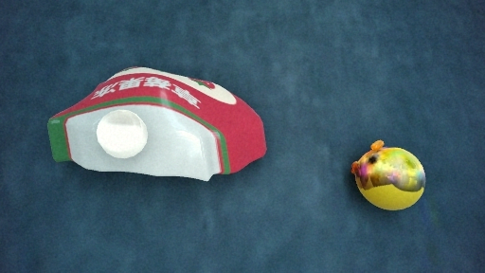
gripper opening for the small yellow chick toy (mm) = 35
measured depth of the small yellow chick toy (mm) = 184
